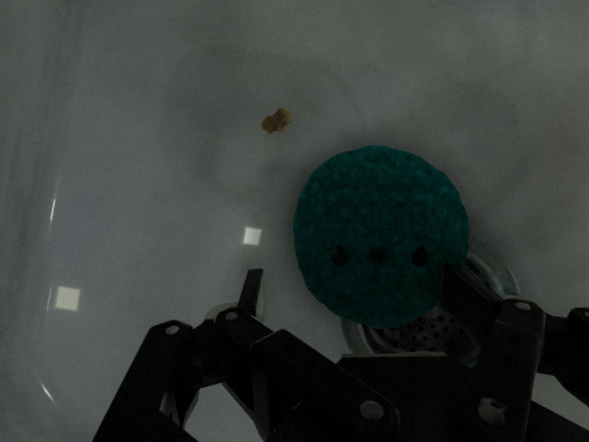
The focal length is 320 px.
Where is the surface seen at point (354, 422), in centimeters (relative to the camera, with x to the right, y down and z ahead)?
(1.2, 4.1, 6.5)

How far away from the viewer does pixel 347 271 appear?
17.1 centimetres

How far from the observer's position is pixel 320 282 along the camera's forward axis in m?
0.172

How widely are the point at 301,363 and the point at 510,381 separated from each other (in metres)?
0.048

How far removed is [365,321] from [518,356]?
0.093m

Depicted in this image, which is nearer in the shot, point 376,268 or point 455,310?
point 455,310

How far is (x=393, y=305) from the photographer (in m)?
0.169

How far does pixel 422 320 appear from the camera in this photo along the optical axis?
0.752 ft

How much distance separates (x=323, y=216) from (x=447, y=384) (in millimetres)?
102

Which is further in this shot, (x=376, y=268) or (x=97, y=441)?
(x=376, y=268)

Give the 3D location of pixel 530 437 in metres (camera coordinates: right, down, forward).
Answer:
(0.049, 0.045, 0.067)

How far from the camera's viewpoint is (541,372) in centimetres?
10.9

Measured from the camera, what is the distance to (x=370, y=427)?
64 millimetres

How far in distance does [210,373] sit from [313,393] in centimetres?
4.7

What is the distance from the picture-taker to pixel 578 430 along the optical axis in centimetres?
7.1

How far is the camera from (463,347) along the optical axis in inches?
8.61

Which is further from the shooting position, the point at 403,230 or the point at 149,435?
the point at 403,230
